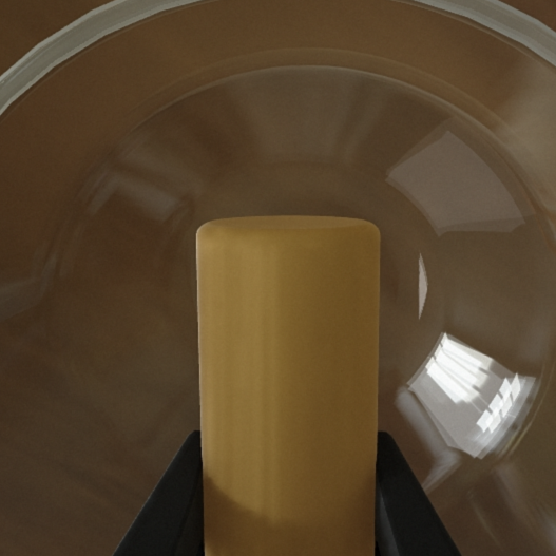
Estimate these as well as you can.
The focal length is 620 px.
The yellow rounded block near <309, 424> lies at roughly 0.08 metres from the camera.
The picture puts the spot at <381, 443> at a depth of 0.09 metres.
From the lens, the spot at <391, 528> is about 0.07 metres away.
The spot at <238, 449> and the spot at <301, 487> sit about 0.01 metres from each other.
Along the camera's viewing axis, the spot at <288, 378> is 0.07 metres out.
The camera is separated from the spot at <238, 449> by 0.08 metres.
